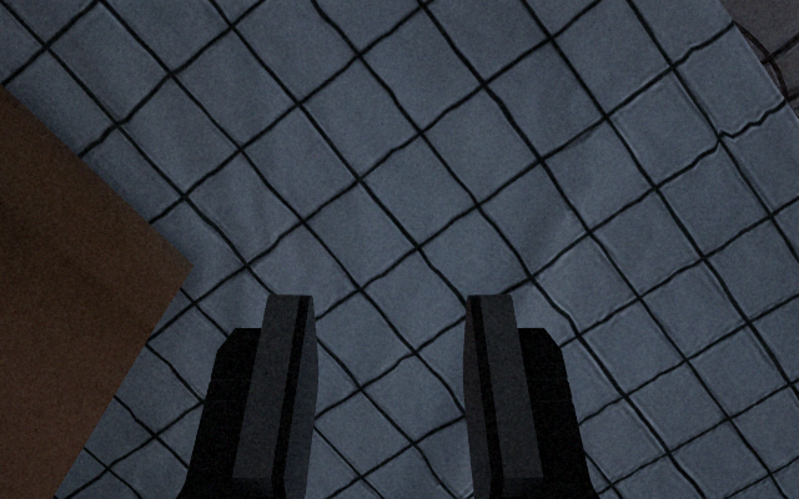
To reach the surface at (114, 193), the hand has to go left.
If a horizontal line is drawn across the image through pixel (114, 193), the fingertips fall below it.
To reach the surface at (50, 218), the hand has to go left.
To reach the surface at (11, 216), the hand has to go left.
